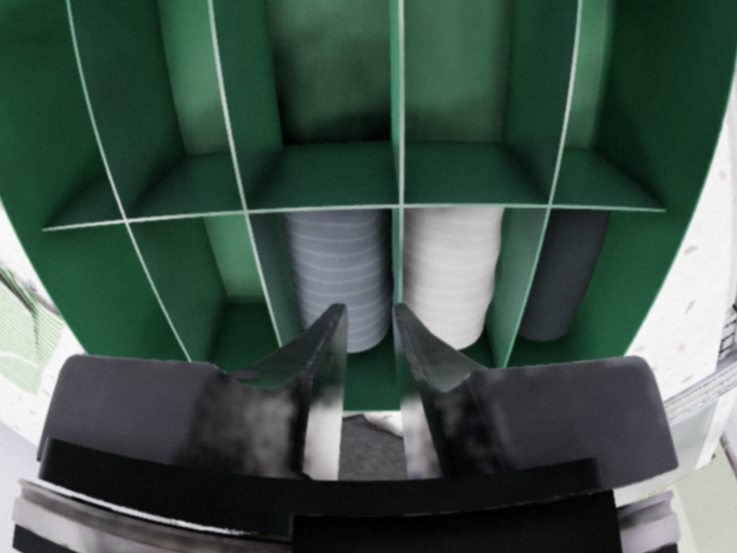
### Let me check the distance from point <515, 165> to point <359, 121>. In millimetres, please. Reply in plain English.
roughly 82 mm

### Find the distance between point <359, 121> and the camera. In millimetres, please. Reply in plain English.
The depth is 193 mm.

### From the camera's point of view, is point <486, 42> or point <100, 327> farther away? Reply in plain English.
Point <100, 327>, it's more distant.

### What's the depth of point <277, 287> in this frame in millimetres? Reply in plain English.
It's 192 mm away.

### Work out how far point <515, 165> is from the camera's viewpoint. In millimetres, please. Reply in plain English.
Approximately 173 mm.

